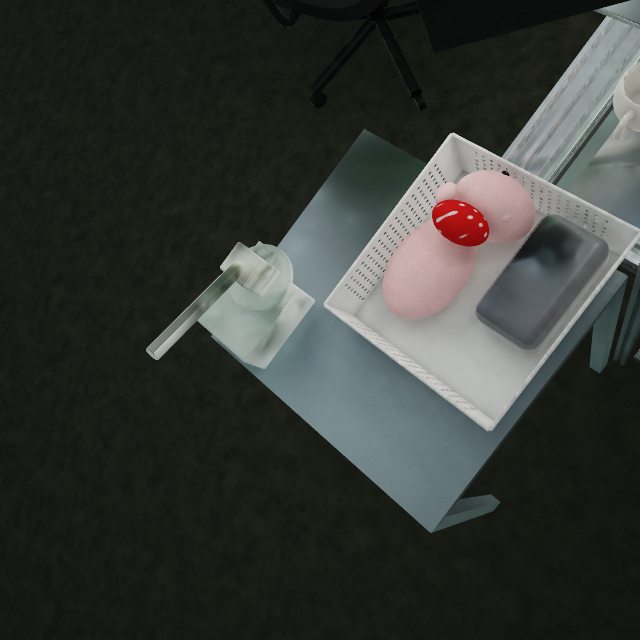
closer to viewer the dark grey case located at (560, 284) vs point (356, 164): The dark grey case located at (560, 284).
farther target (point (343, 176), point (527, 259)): Point (343, 176).
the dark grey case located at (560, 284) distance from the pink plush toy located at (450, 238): 167 mm.
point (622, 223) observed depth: 842 mm.
